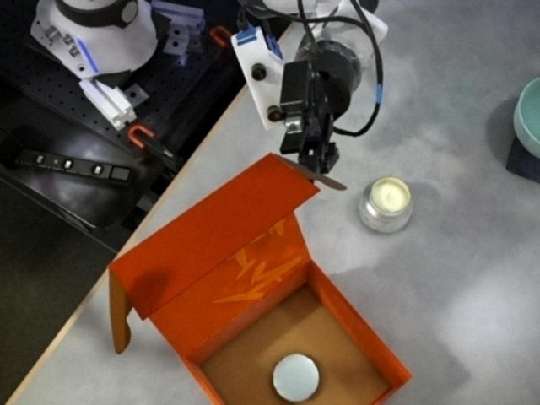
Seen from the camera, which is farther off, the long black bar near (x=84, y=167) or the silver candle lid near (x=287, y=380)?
In this photo, of the long black bar near (x=84, y=167) and the silver candle lid near (x=287, y=380), the more distant one is the long black bar.
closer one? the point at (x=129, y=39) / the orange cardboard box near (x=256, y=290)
Between the point at (x=129, y=39) and the orange cardboard box near (x=256, y=290), the lens is nearest to the orange cardboard box near (x=256, y=290).
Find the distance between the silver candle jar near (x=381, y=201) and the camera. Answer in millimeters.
From the viewpoint of this photo, the silver candle jar near (x=381, y=201) is 852 millimeters away.
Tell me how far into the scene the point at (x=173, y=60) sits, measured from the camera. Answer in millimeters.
From the look of it, the point at (x=173, y=60) is 1010 millimeters from the camera.
